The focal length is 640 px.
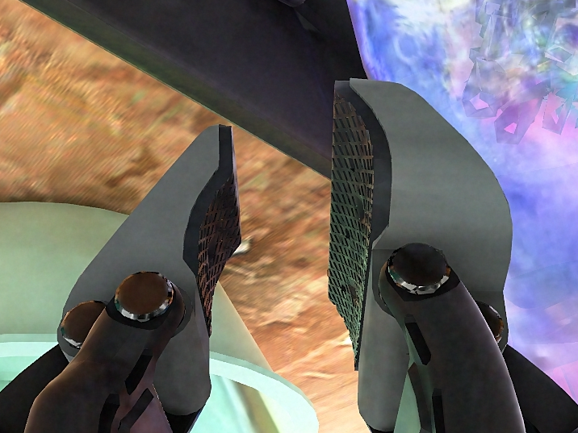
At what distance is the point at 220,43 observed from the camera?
0.599 feet

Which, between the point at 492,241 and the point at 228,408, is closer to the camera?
the point at 492,241

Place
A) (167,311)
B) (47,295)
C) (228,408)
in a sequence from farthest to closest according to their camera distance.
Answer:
1. (228,408)
2. (47,295)
3. (167,311)

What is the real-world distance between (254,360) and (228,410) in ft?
0.401

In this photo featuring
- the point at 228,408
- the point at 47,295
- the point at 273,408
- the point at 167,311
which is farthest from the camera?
the point at 228,408

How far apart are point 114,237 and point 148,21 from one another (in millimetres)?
77

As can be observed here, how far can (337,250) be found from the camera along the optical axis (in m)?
0.127

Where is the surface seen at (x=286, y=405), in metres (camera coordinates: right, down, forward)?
(-0.001, 0.086, 0.290)

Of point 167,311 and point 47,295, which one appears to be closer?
point 167,311

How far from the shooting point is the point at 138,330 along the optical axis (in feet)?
0.274

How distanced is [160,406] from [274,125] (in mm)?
114

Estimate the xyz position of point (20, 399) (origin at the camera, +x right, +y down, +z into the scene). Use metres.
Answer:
(-0.039, 0.026, 0.092)

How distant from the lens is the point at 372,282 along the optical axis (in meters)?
0.089

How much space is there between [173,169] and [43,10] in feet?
0.198

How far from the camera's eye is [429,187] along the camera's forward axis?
8.8cm

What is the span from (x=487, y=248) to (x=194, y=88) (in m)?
0.105

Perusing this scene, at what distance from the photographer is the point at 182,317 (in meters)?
0.093

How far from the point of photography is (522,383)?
0.305ft

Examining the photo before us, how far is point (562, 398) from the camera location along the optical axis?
3.60 inches

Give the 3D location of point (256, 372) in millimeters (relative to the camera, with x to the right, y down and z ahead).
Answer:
(-13, 61, 252)

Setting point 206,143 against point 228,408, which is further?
point 228,408

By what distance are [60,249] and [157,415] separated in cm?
19.0

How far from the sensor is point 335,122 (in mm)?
104
